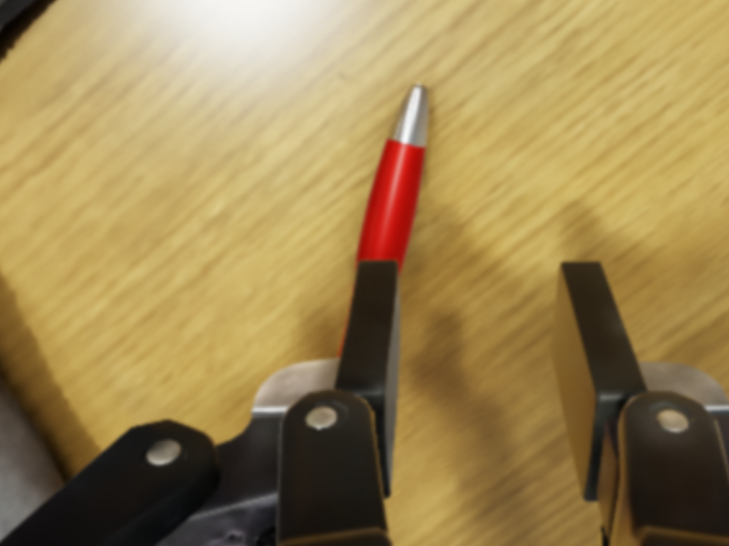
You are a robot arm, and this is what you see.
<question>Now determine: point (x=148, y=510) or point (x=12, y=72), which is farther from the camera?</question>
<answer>point (x=12, y=72)</answer>
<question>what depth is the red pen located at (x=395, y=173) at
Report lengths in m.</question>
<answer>about 0.190 m</answer>
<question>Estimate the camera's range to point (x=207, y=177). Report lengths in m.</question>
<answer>about 0.205 m</answer>
